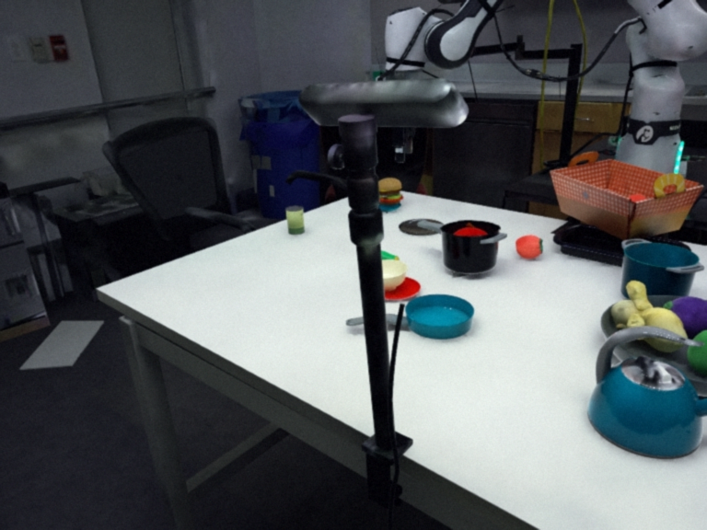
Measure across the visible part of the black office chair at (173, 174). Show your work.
Physical size ~ 48.2 cm
Edge pixels: (153, 121), (195, 232)
Size in the image = sqrt((195 - 153)**2 + (232 - 121)**2) = 119 px
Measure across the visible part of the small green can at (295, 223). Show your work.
Physical size ~ 6.9 cm
Edge pixels: (294, 206), (297, 234)
Size in the image = sqrt((297 - 294)**2 + (234 - 206)**2) = 28 px
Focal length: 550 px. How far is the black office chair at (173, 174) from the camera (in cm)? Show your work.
Distance from the camera = focal length * physical size / size in the image = 550 * 48.2 / 119 = 222.8 cm
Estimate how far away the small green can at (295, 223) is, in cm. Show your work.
Distance from the camera = focal length * physical size / size in the image = 550 * 6.9 / 28 = 135.5 cm
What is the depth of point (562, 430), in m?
0.67
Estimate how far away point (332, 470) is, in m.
1.66
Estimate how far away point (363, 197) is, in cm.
50.2
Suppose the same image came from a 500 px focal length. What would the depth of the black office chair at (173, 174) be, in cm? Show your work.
Distance from the camera = focal length * physical size / size in the image = 500 * 48.2 / 119 = 202.5 cm
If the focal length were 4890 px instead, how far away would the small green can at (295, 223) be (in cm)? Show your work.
Distance from the camera = focal length * physical size / size in the image = 4890 * 6.9 / 28 = 1205.0 cm
